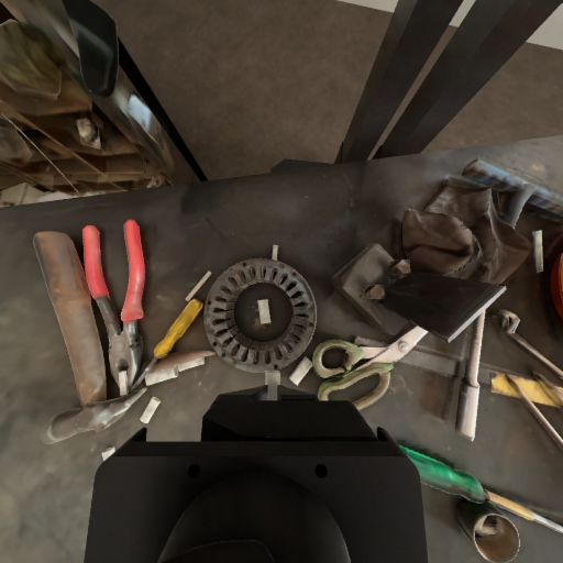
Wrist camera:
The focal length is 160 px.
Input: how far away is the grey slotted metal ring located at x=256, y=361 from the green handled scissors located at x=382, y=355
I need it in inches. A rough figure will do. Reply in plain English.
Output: 6 in
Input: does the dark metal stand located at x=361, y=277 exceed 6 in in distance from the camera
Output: yes
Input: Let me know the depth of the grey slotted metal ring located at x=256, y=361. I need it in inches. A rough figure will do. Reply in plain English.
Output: About 8 in.
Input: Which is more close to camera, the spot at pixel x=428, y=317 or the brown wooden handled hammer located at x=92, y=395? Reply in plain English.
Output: The closer one is the spot at pixel x=428, y=317.
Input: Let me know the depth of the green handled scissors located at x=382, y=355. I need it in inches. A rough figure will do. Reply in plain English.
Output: That's 8 in.
